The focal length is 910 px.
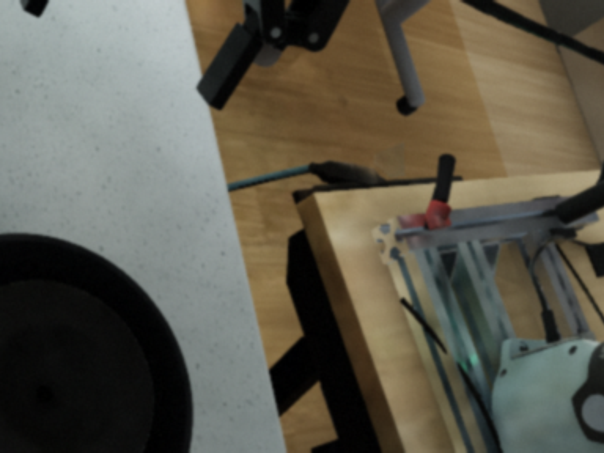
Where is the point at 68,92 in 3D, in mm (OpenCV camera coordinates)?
(-162, -94, 635)

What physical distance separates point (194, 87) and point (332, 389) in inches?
15.37

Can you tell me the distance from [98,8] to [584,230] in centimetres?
79.2

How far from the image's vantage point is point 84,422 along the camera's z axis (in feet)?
1.15

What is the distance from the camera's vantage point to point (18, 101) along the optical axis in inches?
23.83

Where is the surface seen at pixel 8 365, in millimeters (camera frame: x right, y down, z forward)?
(-109, 52, 340)

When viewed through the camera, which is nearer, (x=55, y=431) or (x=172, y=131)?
(x=55, y=431)

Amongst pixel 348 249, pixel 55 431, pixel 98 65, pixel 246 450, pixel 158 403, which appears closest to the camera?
pixel 55 431

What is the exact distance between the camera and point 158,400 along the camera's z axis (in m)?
0.40

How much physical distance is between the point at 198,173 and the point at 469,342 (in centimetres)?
38.6

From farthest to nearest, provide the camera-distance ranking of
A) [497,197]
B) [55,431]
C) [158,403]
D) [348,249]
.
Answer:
[497,197]
[348,249]
[158,403]
[55,431]

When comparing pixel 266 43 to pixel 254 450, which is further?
pixel 254 450

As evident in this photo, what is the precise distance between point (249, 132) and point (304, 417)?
660 mm

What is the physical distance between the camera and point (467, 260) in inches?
38.82

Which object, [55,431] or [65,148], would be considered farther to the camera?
[65,148]

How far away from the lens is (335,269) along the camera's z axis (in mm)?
922

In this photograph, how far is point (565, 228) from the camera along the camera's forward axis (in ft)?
3.79

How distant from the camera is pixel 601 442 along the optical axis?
830 mm

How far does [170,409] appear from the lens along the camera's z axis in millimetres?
392

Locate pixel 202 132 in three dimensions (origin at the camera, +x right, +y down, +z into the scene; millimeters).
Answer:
(-77, -72, 702)

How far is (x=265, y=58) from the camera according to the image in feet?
1.37

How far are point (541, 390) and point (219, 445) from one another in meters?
0.40

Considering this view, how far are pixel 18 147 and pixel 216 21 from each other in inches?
64.88
